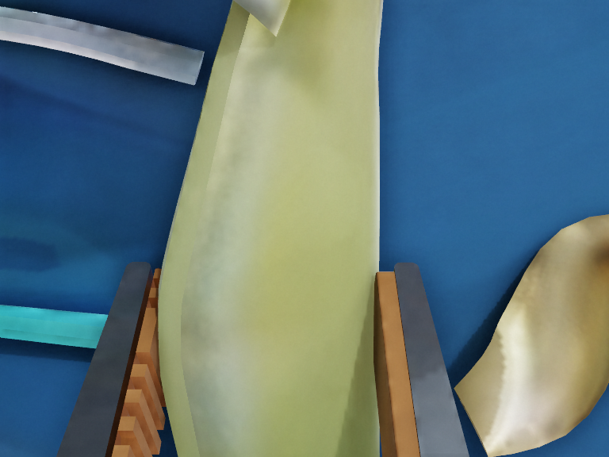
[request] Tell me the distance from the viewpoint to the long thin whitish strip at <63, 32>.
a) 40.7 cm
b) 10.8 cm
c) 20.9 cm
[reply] b
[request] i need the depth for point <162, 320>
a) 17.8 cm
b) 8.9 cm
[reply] b
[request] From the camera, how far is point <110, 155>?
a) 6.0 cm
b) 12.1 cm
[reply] b
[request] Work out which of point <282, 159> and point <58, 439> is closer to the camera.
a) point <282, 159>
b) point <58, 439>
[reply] a
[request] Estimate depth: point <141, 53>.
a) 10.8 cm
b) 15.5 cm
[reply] a
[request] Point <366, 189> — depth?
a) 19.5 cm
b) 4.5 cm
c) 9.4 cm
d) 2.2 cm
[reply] c
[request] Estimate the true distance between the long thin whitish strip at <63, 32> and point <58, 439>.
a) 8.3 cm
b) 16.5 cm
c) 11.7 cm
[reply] a
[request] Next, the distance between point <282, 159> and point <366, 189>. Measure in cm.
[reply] 1.8 cm.
